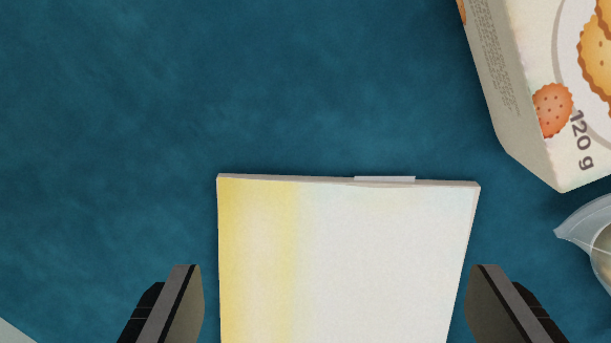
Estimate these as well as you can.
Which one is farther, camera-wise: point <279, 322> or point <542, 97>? Point <279, 322>
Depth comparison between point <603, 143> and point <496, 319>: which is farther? Point <603, 143>
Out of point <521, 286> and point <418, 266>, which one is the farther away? Point <418, 266>
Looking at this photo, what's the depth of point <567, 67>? 15.5cm
